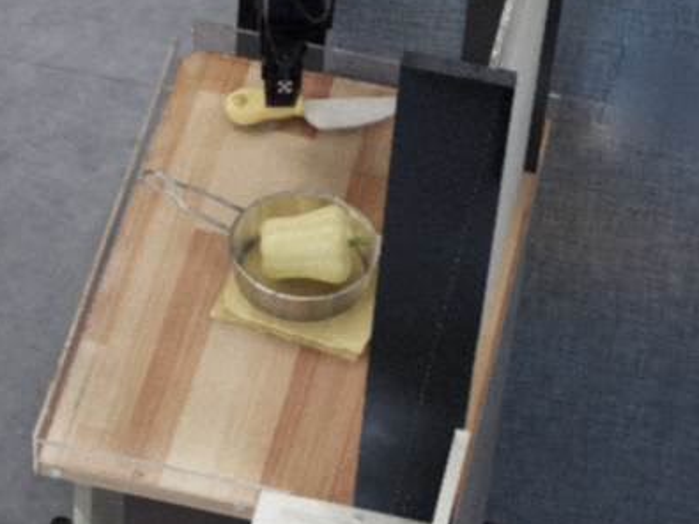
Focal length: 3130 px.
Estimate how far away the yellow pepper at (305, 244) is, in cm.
212.5
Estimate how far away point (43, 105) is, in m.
2.982
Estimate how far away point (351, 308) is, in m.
2.087
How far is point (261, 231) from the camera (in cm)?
209.4
